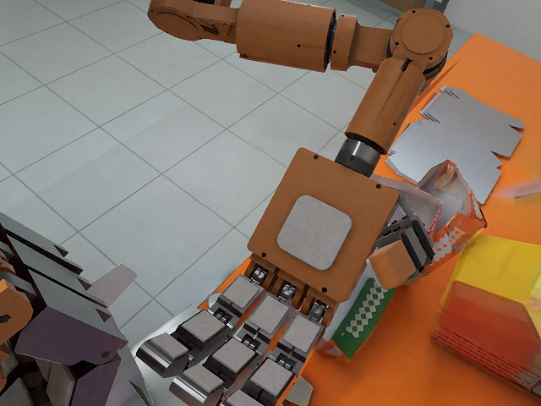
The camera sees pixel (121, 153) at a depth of 183.7 centimeters.
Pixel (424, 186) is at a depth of 57.4 centimeters.
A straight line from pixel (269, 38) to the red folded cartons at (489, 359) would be 47.7 centimeters long.
